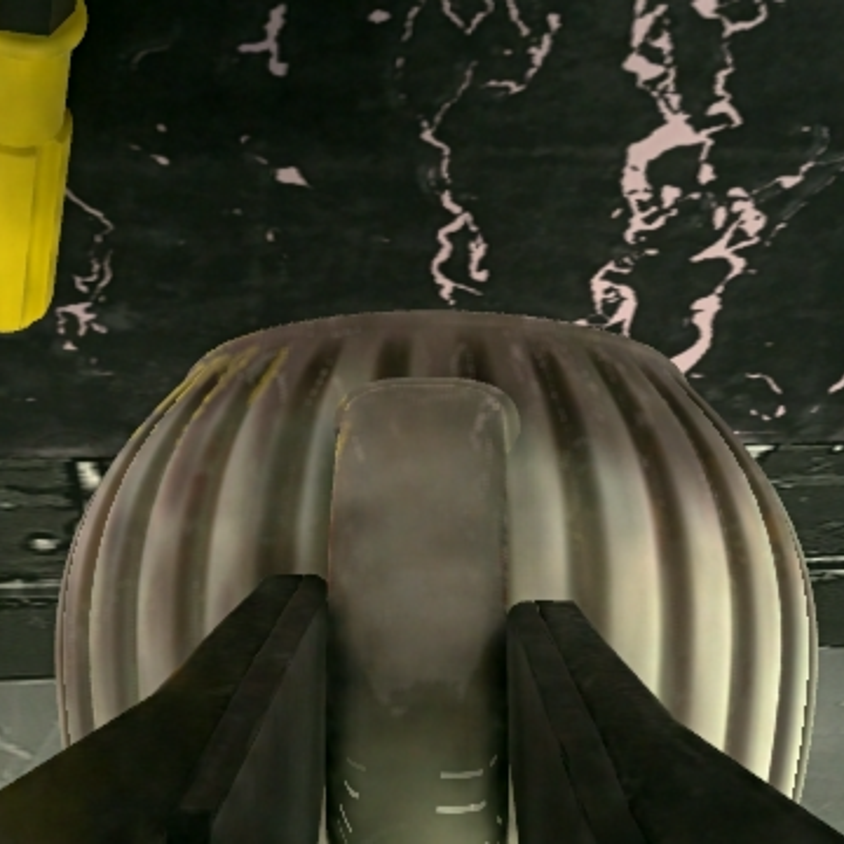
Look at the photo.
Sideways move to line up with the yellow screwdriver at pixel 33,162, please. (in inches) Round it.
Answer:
left 3 in
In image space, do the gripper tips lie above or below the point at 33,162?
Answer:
below
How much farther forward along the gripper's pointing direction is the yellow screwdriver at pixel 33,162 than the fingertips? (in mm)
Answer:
127 mm
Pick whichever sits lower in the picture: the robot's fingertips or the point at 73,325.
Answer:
the robot's fingertips
